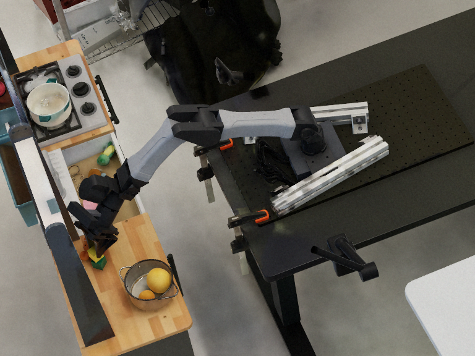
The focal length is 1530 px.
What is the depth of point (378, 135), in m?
4.043
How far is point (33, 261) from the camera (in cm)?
487.6
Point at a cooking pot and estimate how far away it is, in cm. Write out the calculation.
Pixel: (39, 114)
Edge pixels: (31, 116), (68, 92)
Size in the image = √((68 − 31)² + (116 − 92)²) = 44 px
True size ≈ 12.6 cm
Depth = focal length × true size / size in the image = 1530 × 12.6 / 44 = 438.1 cm
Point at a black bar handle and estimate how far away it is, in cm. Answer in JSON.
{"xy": [99, 80], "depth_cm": 460.3}
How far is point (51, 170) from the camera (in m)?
4.085
